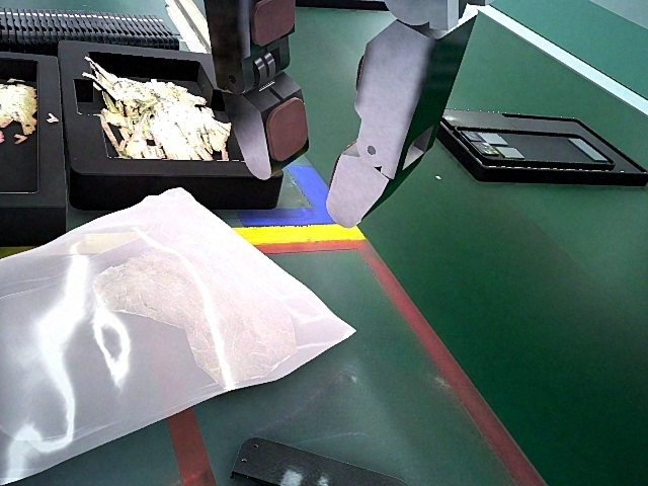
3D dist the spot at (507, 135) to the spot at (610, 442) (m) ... 0.354
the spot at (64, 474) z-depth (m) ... 0.261
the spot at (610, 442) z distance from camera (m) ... 0.348
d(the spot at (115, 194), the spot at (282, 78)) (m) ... 0.123
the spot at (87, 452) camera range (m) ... 0.272
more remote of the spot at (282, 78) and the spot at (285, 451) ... spot at (282, 78)
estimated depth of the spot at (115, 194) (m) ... 0.406
